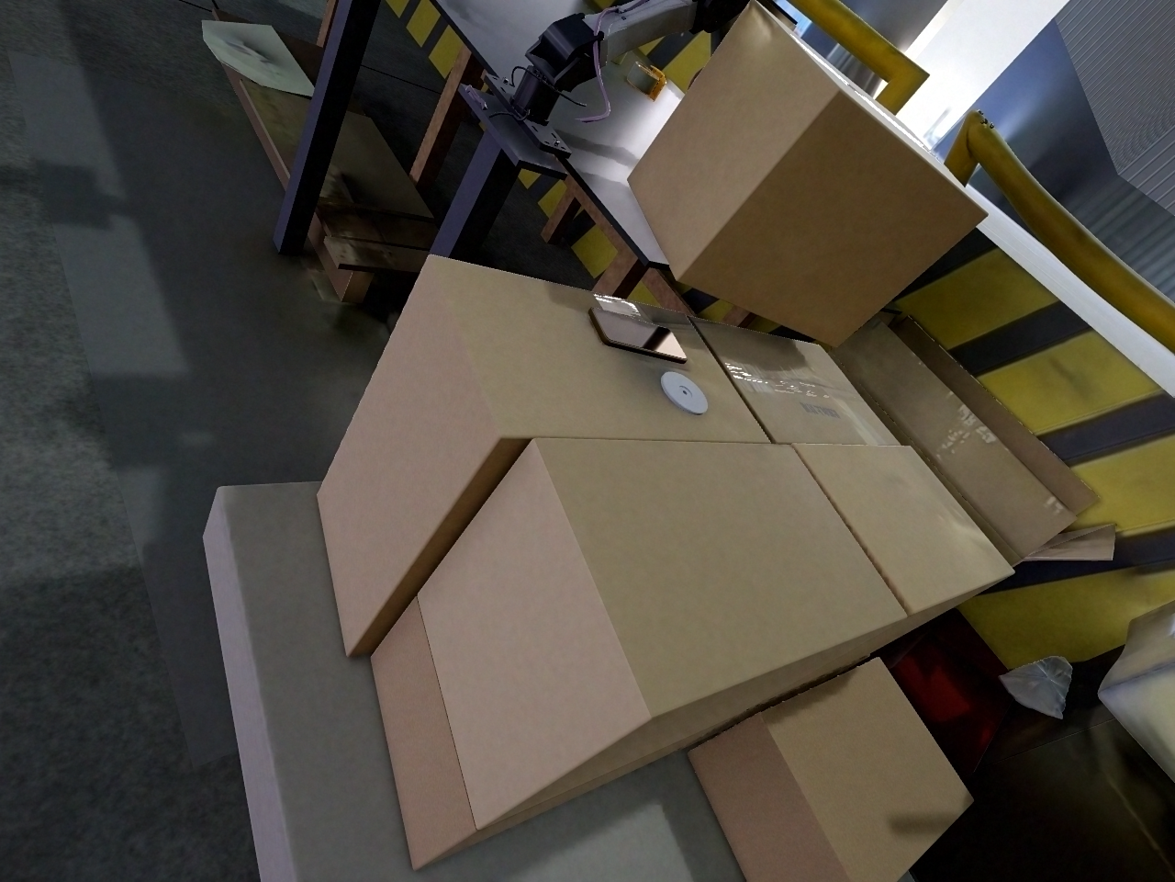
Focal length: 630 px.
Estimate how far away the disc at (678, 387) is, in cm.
90.5
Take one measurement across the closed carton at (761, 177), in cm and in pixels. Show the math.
Actual size: about 51.8 cm
Endpoints: (676, 107), (899, 293)
Apparent size = sqrt((899 - 676)^2 + (293 - 107)^2) = 290 px
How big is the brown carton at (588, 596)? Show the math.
Actual size: about 57.1 cm
Endpoints: (435, 666), (823, 492)
Apparent size = sqrt((823 - 435)^2 + (666 - 492)^2) = 425 px
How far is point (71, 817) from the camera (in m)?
0.78
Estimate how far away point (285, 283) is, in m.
1.61
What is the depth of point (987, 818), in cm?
133.9
